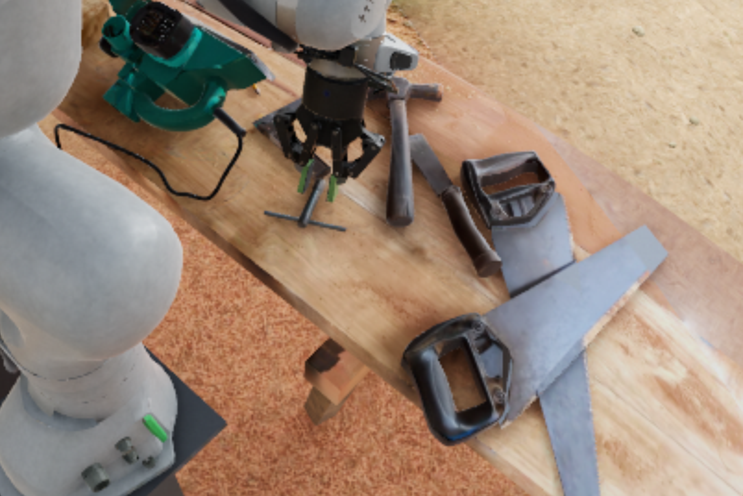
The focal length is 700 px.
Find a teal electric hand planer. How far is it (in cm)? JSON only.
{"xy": [169, 37], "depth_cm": 84.7}
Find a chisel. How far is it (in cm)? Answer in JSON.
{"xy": [420, 147], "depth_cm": 94.5}
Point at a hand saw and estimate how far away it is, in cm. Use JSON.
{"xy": [535, 356], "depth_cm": 76.1}
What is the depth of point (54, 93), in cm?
35.9
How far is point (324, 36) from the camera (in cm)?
62.0
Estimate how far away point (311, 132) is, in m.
0.819
